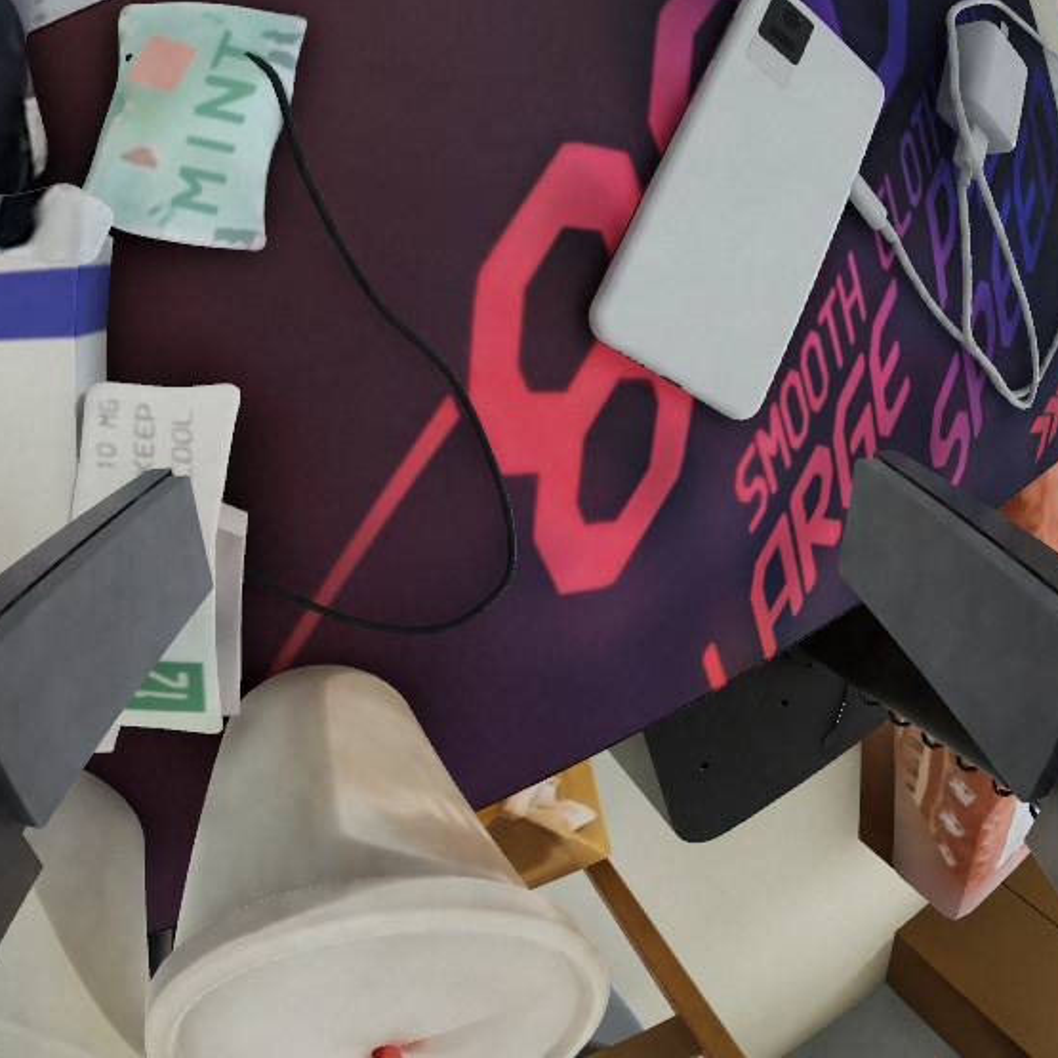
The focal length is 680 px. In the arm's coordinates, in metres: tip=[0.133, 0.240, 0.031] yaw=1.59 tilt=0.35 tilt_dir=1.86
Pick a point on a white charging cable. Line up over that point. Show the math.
White charging cable: pixel (956, 332)
Spot straight below the gripper: (389, 409)
Gap right in the picture ≈ 0.247 m
Gap up in the picture ≈ 0.023 m
Picture right, in the arm's axes = (cos(yaw), sin(yaw)) = (cos(1.59), sin(1.59)) = (-0.019, 1.000)
Picture up, in the arm's axes = (-sin(yaw), cos(yaw)) = (-1.000, -0.019)
Move = gap right × picture right + gap up × picture up = 0.247 × (-0.019, 1.000) + 0.023 × (-1.000, -0.019) = (-0.028, 0.247) m
Goal = tip + move = (0.133, 0.240) + (-0.028, 0.247) = (0.105, 0.487) m
Distance to move = √((-0.028)² + 0.247²) = 0.249 m
Lined up already (within 0.02 m)? 0.249 ≥ 0.02, so no
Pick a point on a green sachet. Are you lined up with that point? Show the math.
Green sachet: pixel (153, 178)
Spot straight below the gripper: (389, 409)
Gap right in the picture ≈ -0.061 m
Gap up in the picture ≈ 0.068 m
Picture right, in the arm's axes = (cos(yaw), sin(yaw)) = (cos(1.59), sin(1.59)) = (-0.019, 1.000)
Picture up, in the arm's axes = (-sin(yaw), cos(yaw)) = (-1.000, -0.019)
Move = gap right × picture right + gap up × picture up = -0.061 × (-0.019, 1.000) + 0.068 × (-1.000, -0.019) = (-0.067, -0.062) m
Goal = tip + move = (0.133, 0.240) + (-0.067, -0.062) = (0.066, 0.178) m
Distance to move = √((-0.067)² + (-0.062)²) = 0.091 m
Lined up (within 0.02 m)? 0.091 ≥ 0.02, so no
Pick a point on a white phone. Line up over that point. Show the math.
White phone: pixel (788, 119)
Spot straight below the gripper: (389, 409)
Gap right in the picture ≈ 0.138 m
Gap up in the picture ≈ 0.096 m
Picture right, in the arm's axes = (cos(yaw), sin(yaw)) = (cos(1.59), sin(1.59)) = (-0.019, 1.000)
Picture up, in the arm's axes = (-sin(yaw), cos(yaw)) = (-1.000, -0.019)
Move = gap right × picture right + gap up × picture up = 0.138 × (-0.019, 1.000) + 0.096 × (-1.000, -0.019) = (-0.099, 0.136) m
Goal = tip + move = (0.133, 0.240) + (-0.099, 0.136) = (0.034, 0.376) m
Distance to move = √((-0.099)² + 0.136²) = 0.168 m
Lined up already (within 0.02 m)? 0.168 ≥ 0.02, so no
